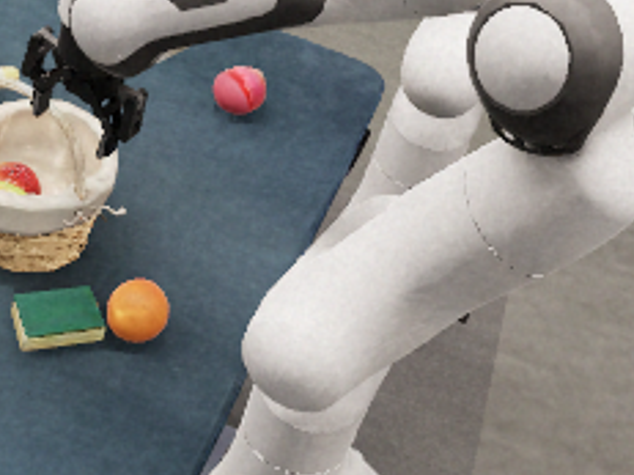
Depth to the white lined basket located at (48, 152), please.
4.9 ft
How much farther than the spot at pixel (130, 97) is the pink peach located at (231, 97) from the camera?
1.8 ft
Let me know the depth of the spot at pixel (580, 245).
2.8 ft
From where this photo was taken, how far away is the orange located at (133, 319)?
4.4 ft
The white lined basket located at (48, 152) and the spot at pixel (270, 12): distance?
2.3 ft
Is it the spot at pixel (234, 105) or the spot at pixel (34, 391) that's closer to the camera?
The spot at pixel (34, 391)
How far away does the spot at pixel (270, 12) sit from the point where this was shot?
2.9 ft
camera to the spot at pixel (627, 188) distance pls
2.7 ft
